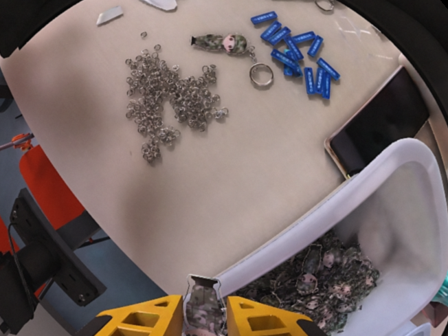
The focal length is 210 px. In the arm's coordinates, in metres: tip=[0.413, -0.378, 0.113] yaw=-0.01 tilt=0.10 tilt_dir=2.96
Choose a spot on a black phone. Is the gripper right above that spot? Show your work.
Black phone: pixel (380, 125)
Where the gripper would land: (220, 203)
Gap right in the picture ≈ 0.178 m
Gap up in the picture ≈ 0.102 m
Picture right, in the arm's axes = (cos(yaw), sin(yaw)) = (cos(-0.01), sin(-0.01)) = (1.000, -0.010)
Picture up, in the arm's axes = (-sin(yaw), cos(yaw)) = (0.010, 1.000)
Move = gap right × picture right + gap up × picture up = 0.178 × (1.000, -0.010) + 0.102 × (0.010, 1.000) = (0.179, 0.100) m
New position = tip + move = (0.413, -0.378) + (0.179, 0.100) = (0.592, -0.278) m
Length of the move = √(0.179² + 0.100²) = 0.205 m
Lined up (within 0.02 m)? 0.205 ≥ 0.02, so no
